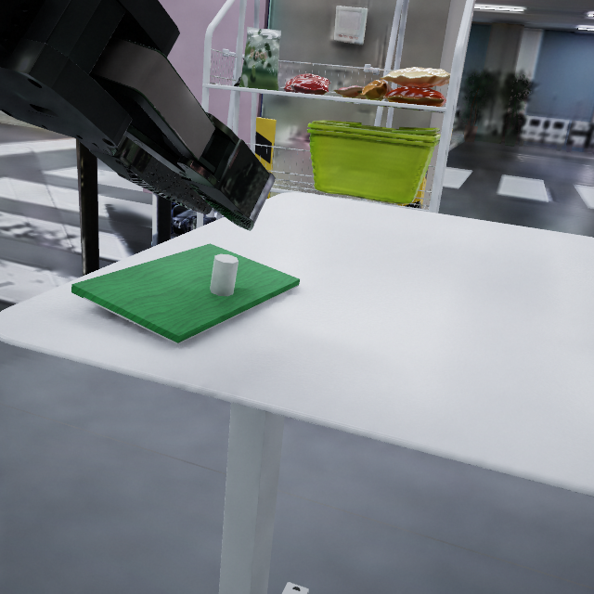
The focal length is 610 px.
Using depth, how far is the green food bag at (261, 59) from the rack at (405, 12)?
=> Going straight from the green food bag at (261, 59) to the rack at (405, 12) covers 64 cm.
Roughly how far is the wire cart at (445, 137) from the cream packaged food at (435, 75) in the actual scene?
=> The Euclidean distance from the wire cart at (445, 137) to the cream packaged food at (435, 75) measures 16 cm.
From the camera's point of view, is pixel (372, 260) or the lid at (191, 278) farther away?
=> Looking at the lid at (191, 278) and pixel (372, 260), the one further back is pixel (372, 260).
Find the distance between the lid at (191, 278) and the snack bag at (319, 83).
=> Measured in 3D, the distance from the lid at (191, 278) to the snack bag at (319, 83) is 138 cm.
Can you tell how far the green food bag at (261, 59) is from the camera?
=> From where the picture was taken, the green food bag at (261, 59) is about 171 cm away.
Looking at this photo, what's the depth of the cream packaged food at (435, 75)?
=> The cream packaged food at (435, 75) lies at roughly 158 cm from the camera.
